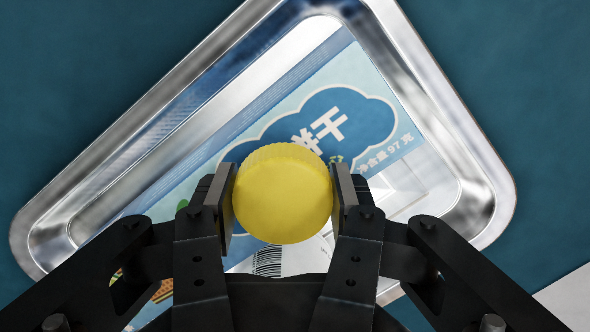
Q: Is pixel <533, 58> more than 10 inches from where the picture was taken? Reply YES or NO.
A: NO
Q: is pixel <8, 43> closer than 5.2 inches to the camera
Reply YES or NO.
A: NO
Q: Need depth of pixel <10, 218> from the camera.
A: 10.1 inches
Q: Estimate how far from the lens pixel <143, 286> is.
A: 5.2 inches
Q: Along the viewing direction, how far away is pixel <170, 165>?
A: 9.4 inches
